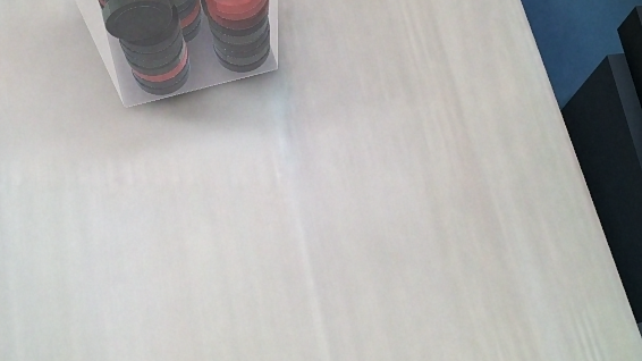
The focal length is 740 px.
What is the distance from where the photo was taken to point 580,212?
14.92 inches

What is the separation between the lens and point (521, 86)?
0.401 m

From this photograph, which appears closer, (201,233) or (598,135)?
(201,233)

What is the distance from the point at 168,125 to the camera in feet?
1.257

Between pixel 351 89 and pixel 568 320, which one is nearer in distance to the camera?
pixel 568 320

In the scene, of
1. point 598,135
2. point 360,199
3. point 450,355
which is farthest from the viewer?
point 598,135

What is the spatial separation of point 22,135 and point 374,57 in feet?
0.621

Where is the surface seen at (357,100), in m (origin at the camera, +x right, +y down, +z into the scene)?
(0.019, -0.042, 0.394)

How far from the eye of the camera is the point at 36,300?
0.349 meters

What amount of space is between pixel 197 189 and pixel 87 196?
0.055 metres

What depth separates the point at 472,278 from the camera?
0.364 m

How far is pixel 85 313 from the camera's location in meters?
0.348

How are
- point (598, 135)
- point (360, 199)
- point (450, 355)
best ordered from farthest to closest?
point (598, 135)
point (360, 199)
point (450, 355)

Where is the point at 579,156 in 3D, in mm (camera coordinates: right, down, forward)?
(159, -15, 462)

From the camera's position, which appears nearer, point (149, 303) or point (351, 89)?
point (149, 303)

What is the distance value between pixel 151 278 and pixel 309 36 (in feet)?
0.506

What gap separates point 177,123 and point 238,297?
0.097 meters

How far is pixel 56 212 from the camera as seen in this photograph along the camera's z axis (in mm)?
364

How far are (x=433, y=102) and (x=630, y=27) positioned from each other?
11.5 centimetres

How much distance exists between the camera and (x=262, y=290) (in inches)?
14.05

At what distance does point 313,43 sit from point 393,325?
0.156 meters

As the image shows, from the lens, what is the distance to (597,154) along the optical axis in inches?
17.24

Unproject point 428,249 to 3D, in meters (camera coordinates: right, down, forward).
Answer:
(0.053, 0.034, 0.368)
